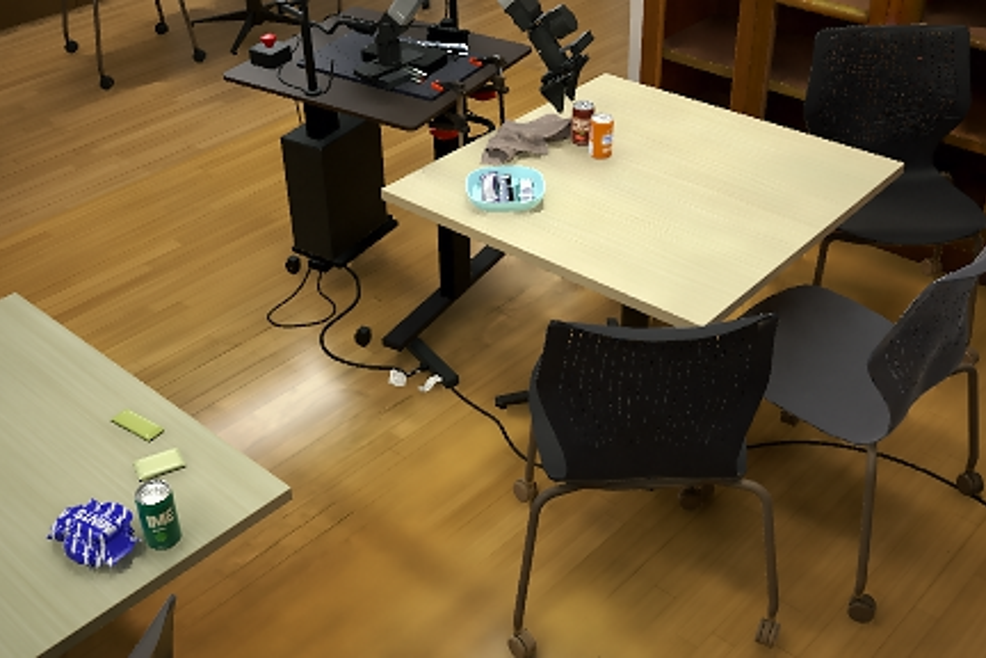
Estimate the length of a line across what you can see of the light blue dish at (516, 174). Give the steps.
Actual size ≈ 18.7 cm
Edge pixels: (466, 189), (544, 189)
Size in pixels = 544 − 466 = 78 px
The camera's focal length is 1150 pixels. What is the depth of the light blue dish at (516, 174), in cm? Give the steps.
Distance = focal length × actual size ÷ size in pixels = 1150 × 18.7 ÷ 78 = 275.7 cm
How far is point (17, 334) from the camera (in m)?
2.32
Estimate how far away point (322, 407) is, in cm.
322.6
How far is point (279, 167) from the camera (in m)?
4.46
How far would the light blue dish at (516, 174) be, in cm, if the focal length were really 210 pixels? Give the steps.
Distance = focal length × actual size ÷ size in pixels = 210 × 18.7 ÷ 78 = 50.3 cm
